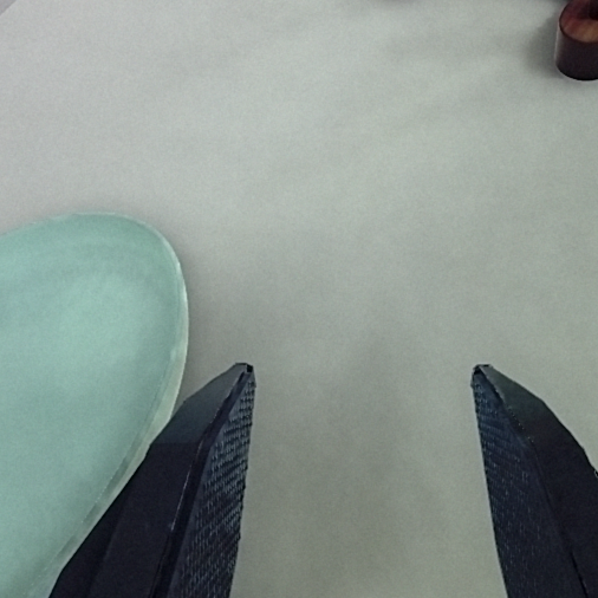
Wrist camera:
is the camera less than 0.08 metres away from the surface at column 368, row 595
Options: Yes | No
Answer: No
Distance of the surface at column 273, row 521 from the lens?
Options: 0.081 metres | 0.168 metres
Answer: 0.168 metres
